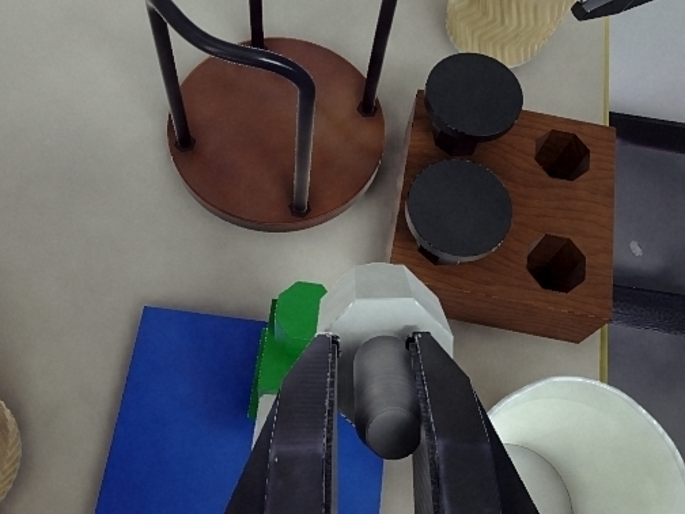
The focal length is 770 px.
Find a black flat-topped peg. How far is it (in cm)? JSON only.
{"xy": [476, 105], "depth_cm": 30.7}
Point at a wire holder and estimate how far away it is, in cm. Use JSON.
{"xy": [276, 162], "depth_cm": 35.8}
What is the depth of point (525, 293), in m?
0.310
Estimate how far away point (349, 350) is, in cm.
12.3
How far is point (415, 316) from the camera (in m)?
0.122
